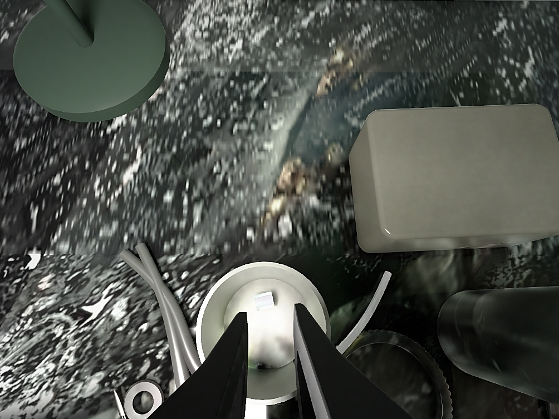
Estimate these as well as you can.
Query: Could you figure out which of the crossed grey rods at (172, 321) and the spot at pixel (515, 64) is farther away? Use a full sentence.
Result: Of the crossed grey rods at (172, 321) and the spot at pixel (515, 64), the camera is farther from the spot at pixel (515, 64).
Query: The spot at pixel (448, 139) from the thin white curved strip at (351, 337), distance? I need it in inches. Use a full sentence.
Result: The distance of the spot at pixel (448, 139) from the thin white curved strip at (351, 337) is about 4.8 in.
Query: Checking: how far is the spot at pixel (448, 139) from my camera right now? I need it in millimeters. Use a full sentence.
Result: From the viewpoint of this photo, the spot at pixel (448, 139) is 180 mm away.
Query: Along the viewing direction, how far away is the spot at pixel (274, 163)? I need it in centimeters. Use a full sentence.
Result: From the lens, the spot at pixel (274, 163) is about 23.0 cm away.
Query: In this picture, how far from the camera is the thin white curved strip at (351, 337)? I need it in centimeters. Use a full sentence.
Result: The thin white curved strip at (351, 337) sits 18.7 cm from the camera.
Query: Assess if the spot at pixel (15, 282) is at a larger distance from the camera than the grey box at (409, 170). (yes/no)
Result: Yes
